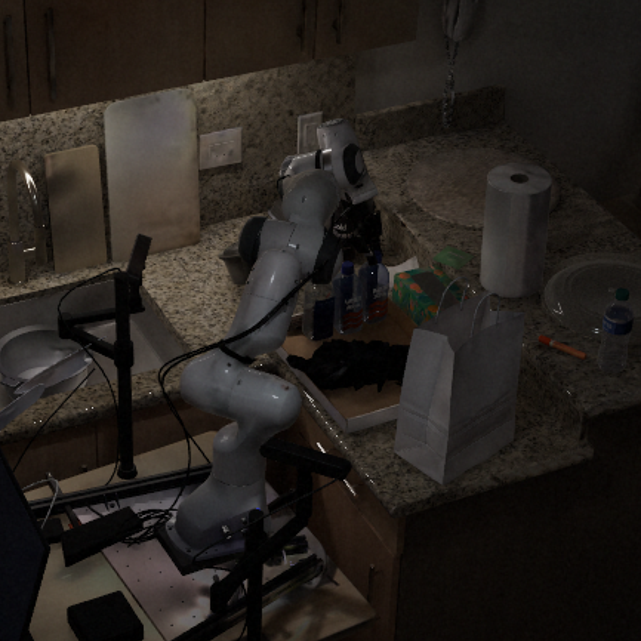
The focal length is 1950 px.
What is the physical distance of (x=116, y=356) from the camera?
13.409 feet

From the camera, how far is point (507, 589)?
445.8cm

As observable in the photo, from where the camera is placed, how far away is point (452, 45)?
5061mm

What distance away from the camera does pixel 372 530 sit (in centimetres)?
429.2

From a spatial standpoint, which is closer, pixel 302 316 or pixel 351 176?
pixel 351 176

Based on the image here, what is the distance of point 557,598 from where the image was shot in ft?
14.96

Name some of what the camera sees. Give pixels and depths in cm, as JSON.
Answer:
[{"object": "white carrier bag", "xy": [441, 421], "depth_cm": 408.6}, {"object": "cutting board", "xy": [166, 144], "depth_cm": 475.2}]

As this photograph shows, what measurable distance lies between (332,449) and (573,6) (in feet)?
4.99

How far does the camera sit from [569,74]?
5299mm

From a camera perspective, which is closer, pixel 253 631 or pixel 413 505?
pixel 253 631

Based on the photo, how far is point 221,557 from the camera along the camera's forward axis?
4025 mm

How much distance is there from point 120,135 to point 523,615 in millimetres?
1482

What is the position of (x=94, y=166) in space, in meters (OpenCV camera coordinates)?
(-0.544, -0.370, 4.701)

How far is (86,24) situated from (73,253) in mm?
772

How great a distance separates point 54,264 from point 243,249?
2.995 ft

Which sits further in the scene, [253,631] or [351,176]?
[351,176]

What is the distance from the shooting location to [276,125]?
4.91m

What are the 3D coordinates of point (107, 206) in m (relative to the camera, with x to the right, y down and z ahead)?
(-0.524, -0.280, 4.807)
